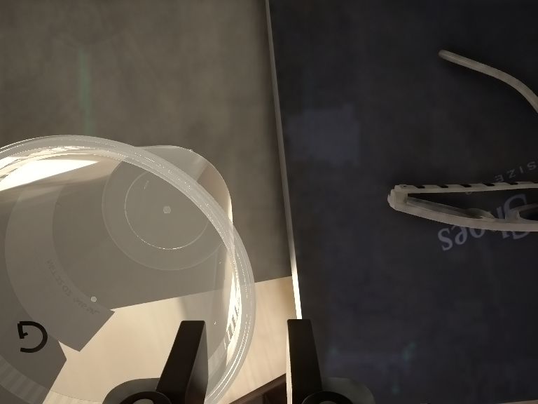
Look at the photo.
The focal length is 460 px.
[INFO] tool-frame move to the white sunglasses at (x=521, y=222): Right by 5.3 inches; up by 0.5 inches; forward by 3.8 inches.
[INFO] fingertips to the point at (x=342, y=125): 6.1 inches.
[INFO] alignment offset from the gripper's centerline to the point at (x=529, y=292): Right by 6.5 inches; down by 1.6 inches.
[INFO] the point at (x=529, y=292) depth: 11.1 inches.
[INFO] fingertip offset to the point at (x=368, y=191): Right by 2.5 inches; up by 0.9 inches; forward by 5.3 inches.
